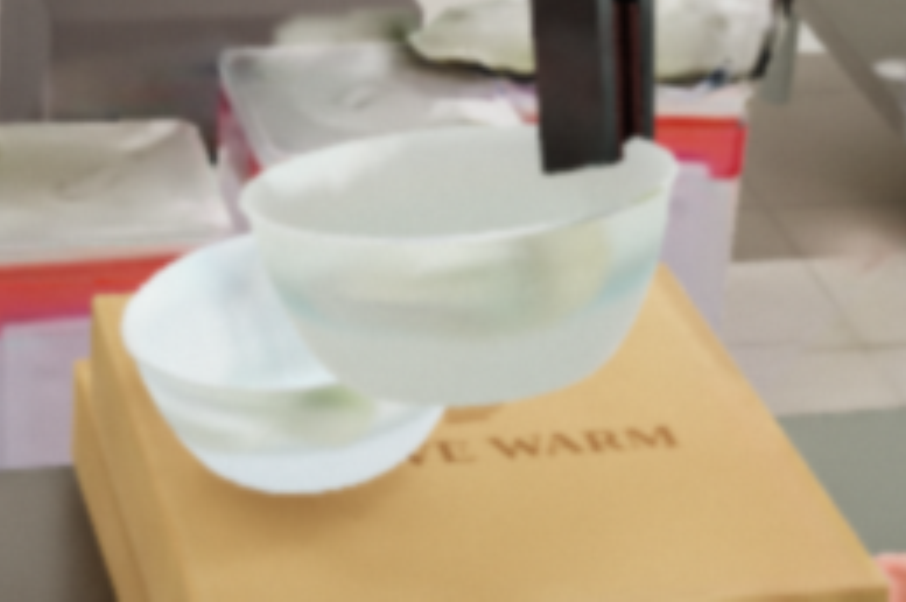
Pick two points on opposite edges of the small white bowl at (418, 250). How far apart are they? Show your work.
Physical size ~ 9.4 cm
Edges: (266, 266), (657, 266)
Size in pixels = 657 - 266 = 391 px
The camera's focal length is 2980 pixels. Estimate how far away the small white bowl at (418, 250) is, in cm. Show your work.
Distance from the camera = focal length * physical size / size in pixels = 2980 * 9.4 / 391 = 71.6 cm
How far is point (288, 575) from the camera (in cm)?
86.0
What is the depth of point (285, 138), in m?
2.557
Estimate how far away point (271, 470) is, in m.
0.885
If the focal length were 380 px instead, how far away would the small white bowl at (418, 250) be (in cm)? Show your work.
Distance from the camera = focal length * physical size / size in pixels = 380 * 9.4 / 391 = 9.1 cm
